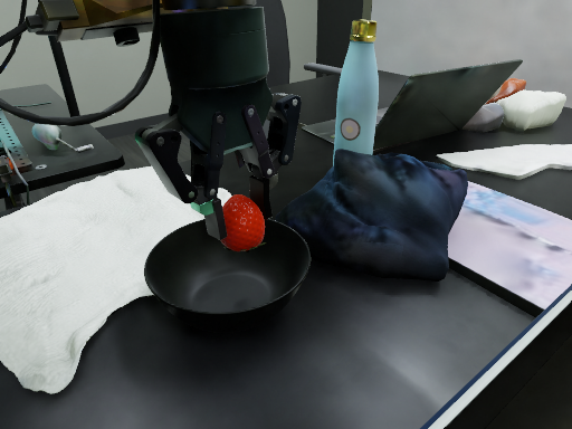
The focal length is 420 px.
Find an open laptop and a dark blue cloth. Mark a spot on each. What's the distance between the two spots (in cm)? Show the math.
Open laptop: pixel (442, 94), depth ≈ 76.9 cm
Dark blue cloth: pixel (397, 209), depth ≈ 48.3 cm
Gap across the image ≈ 27.0 cm
Depth gap = 76.9 − 48.3 = 28.6 cm
Straight-line distance = √(gap across the image² + depth gap²) = √(27.0² + 28.6²) = 39.3 cm
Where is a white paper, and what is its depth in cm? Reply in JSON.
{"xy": [498, 159], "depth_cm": 79.3}
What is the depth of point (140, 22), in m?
0.320
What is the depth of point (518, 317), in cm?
44.2
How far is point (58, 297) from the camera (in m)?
0.469
